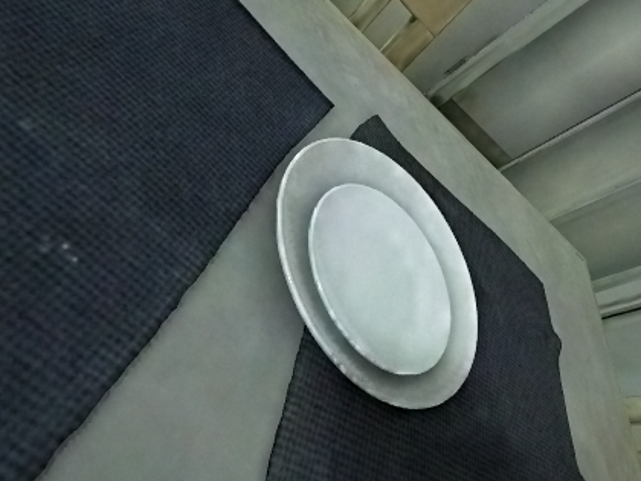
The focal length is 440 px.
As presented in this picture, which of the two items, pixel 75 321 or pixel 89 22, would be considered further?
pixel 89 22

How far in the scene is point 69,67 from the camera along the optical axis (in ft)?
0.753

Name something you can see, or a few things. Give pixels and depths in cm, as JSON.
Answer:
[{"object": "small white plate", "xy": [399, 307], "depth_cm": 31.0}]

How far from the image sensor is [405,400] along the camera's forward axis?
0.852 ft

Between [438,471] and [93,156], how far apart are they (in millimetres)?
278

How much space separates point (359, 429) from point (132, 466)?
12.8cm

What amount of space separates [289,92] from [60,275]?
0.734ft

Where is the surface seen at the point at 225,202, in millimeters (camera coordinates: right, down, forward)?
(-55, -23, 261)

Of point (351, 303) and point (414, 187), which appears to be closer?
point (351, 303)

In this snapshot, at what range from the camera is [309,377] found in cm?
25.1

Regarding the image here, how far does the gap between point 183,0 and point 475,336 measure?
0.325m

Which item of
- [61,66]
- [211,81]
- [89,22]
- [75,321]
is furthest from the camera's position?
[211,81]

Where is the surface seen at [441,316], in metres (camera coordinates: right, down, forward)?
(0.093, 0.057, 0.329)

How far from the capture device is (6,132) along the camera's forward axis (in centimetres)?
19.7

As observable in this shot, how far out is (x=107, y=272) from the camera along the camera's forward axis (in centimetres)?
20.1

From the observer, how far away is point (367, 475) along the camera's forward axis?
0.819 ft

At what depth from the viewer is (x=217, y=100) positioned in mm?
291

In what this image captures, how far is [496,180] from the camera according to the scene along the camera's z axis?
1.907 ft
